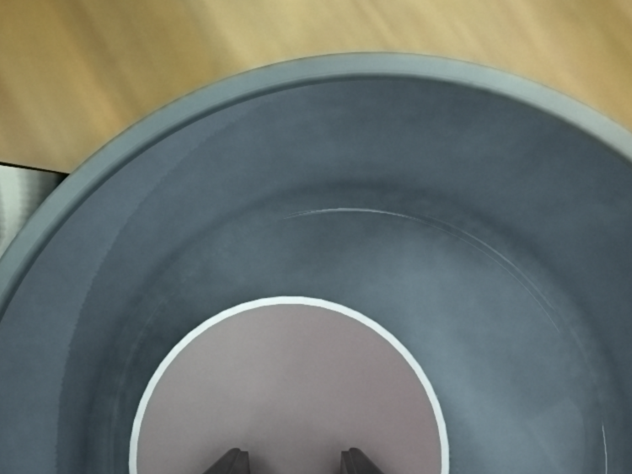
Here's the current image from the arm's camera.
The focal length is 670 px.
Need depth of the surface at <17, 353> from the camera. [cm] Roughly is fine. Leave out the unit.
10
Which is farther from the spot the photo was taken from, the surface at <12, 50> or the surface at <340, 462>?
surface at <12, 50>
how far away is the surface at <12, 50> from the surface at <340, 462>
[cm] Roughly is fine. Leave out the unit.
13
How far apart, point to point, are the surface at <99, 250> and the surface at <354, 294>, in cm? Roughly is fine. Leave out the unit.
6
